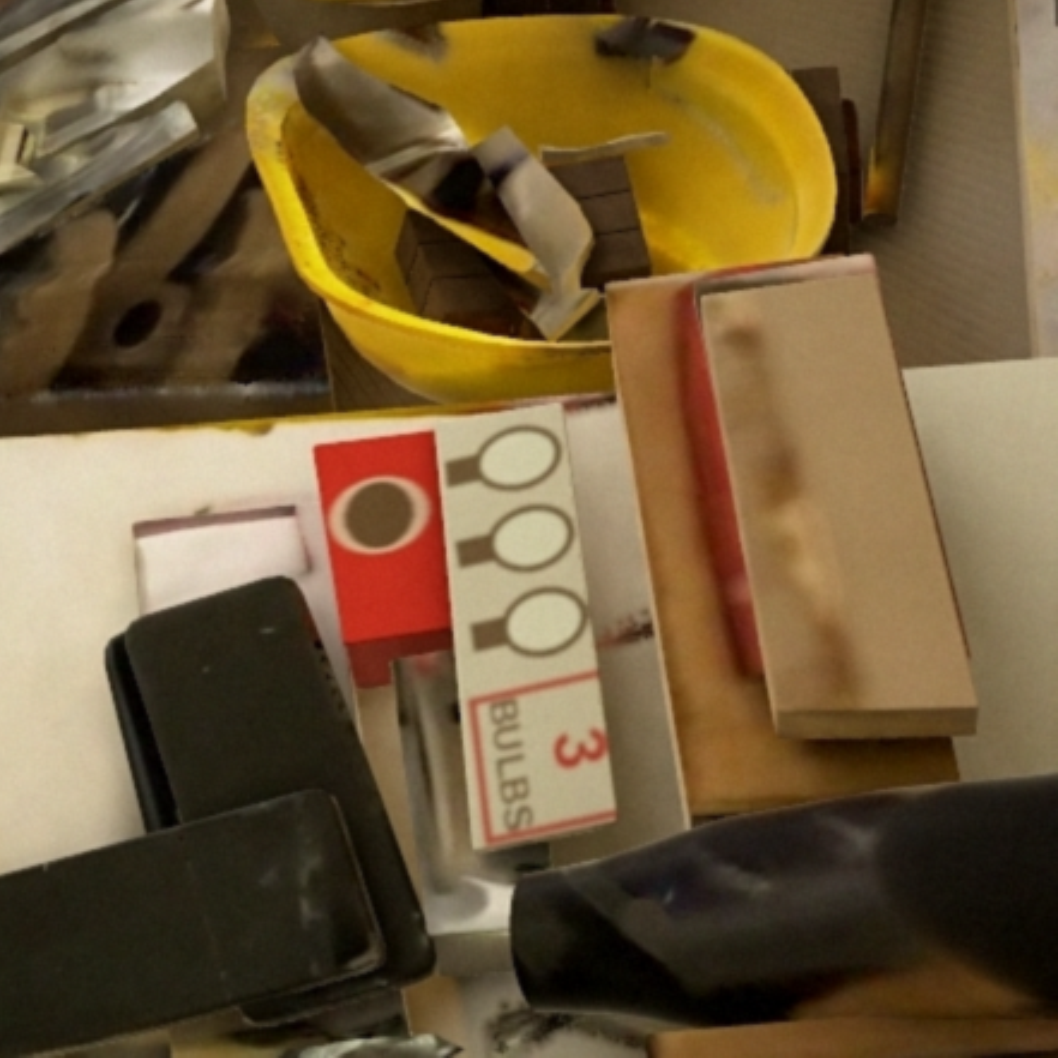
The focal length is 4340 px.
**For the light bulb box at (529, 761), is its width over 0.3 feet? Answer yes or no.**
no

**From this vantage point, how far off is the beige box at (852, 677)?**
Around 4.7 feet.

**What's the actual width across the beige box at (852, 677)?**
Maybe 0.2 feet.

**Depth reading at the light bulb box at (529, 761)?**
4.9 feet.

